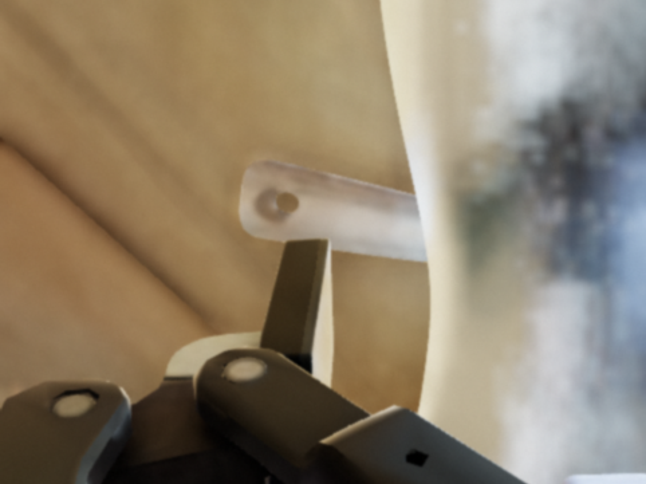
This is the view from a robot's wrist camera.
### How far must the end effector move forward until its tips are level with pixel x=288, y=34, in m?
roughly 0.024 m

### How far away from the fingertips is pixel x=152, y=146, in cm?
roughly 8.4 cm

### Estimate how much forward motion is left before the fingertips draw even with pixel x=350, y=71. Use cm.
roughly 2.5 cm

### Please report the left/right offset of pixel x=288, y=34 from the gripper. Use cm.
5.1 cm to the left

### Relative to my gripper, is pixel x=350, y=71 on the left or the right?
left

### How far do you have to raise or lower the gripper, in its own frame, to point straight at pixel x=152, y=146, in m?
0.014 m up

